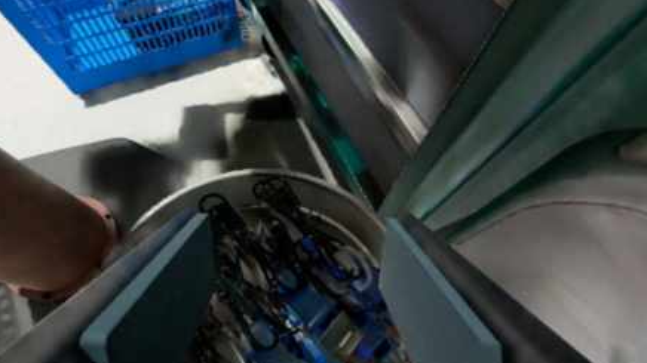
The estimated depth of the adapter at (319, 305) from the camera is 23 centimeters.
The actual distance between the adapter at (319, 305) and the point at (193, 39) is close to 80 centimeters.
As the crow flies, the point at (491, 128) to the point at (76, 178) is 77 centimeters.
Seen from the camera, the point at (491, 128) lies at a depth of 23 centimeters.
